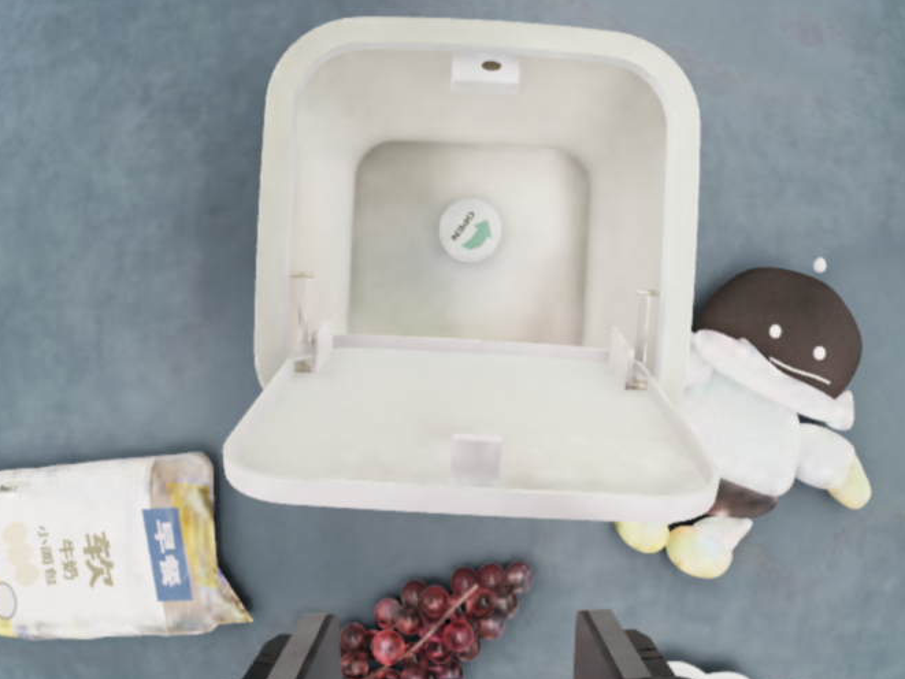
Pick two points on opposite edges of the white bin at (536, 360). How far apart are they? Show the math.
True size ≈ 13.8 cm
Edges: (256, 256), (693, 278)
Apparent size = sqrt((693 - 256)^2 + (278 - 256)^2) = 438 px
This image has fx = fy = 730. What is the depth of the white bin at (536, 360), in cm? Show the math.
Distance from the camera = focal length * true size / apparent size = 730 * 13.8 / 438 = 23.0 cm
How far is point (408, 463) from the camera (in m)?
0.17
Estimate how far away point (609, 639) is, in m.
0.13
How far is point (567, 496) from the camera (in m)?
0.15
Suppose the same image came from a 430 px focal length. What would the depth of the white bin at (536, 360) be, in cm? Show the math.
Distance from the camera = focal length * true size / apparent size = 430 * 13.8 / 438 = 13.5 cm
